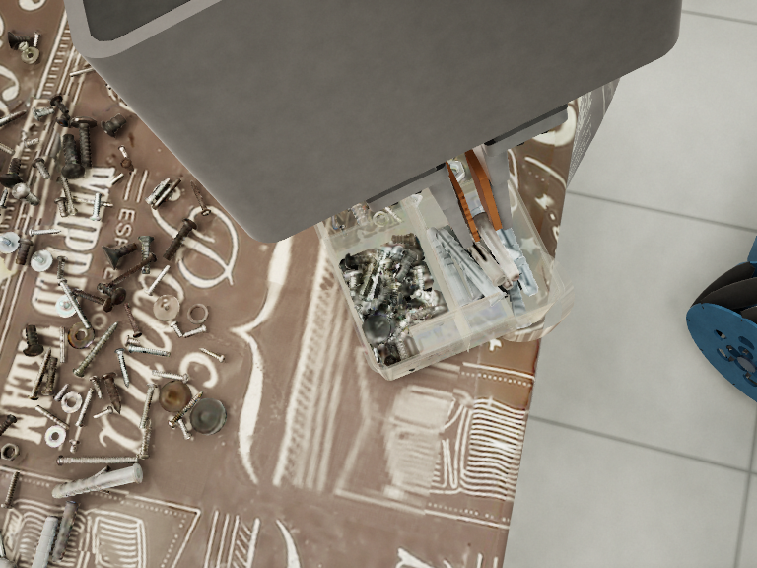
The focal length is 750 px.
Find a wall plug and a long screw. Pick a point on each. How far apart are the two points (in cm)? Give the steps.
Wall plug: pixel (56, 555), depth: about 31.5 cm
Long screw: pixel (113, 329), depth: about 34.3 cm
Difference across the image: about 9.4 cm
Depth difference = 34.3 - 31.5 = 2.8 cm
Distance = sqrt(difference across the image^2 + depth difference^2) = sqrt(9.4^2 + 2.8^2) = 9.8 cm
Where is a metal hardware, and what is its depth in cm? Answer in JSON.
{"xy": [385, 294], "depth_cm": 32.2}
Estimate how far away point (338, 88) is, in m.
0.178
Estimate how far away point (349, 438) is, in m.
0.324
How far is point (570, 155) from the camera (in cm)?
35.3
